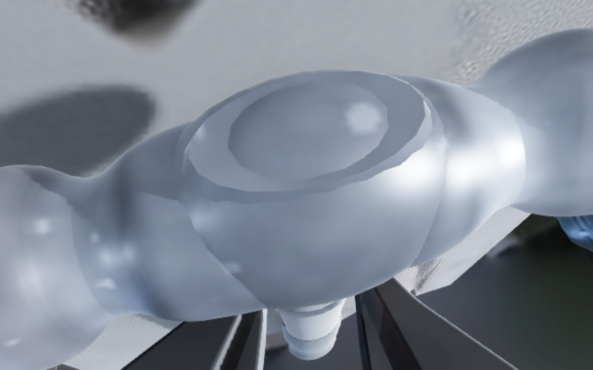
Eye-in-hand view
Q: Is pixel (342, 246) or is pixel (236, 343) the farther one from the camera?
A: pixel (236, 343)
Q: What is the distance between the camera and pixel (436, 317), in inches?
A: 2.8
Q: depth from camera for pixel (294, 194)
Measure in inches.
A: 1.6
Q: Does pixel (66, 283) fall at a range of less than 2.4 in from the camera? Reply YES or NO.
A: YES
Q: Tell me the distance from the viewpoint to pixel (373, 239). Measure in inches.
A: 1.7
